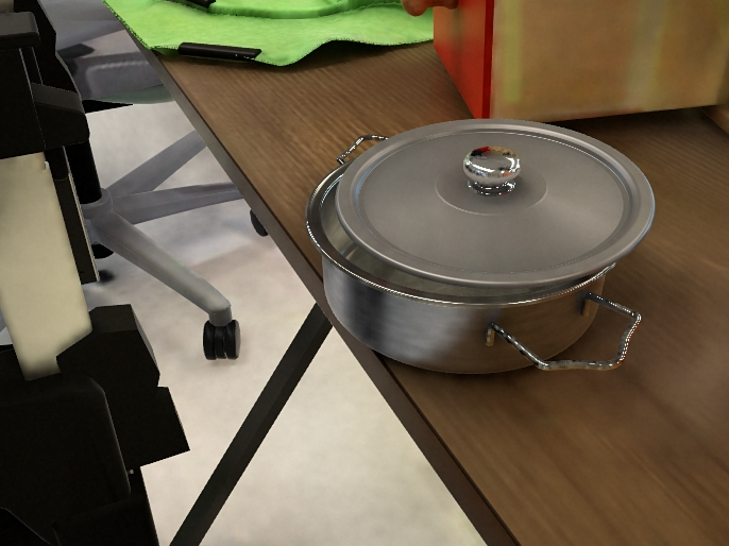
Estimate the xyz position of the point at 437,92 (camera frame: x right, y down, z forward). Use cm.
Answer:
(3.7, -9.2, 40.1)

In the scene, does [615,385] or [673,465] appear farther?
[615,385]

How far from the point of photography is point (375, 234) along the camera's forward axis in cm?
23.4

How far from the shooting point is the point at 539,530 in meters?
0.184

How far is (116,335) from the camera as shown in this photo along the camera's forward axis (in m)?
0.205

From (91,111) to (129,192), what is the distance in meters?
0.254

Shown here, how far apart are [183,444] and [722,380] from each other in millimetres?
159

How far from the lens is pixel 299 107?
1.270 feet

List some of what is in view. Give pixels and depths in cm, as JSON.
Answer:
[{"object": "silver lid", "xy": [528, 204], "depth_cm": 23.6}]

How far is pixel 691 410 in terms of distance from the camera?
0.707 feet

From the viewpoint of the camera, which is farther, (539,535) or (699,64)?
(699,64)

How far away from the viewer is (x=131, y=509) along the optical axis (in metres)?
0.231

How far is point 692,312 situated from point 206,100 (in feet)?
0.838

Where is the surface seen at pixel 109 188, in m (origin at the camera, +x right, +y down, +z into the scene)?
(-0.480, -0.159, 1.480)

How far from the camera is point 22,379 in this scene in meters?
0.206

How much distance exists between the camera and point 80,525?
22.6 cm

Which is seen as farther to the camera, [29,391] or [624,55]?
[624,55]

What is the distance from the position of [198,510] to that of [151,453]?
77.1cm
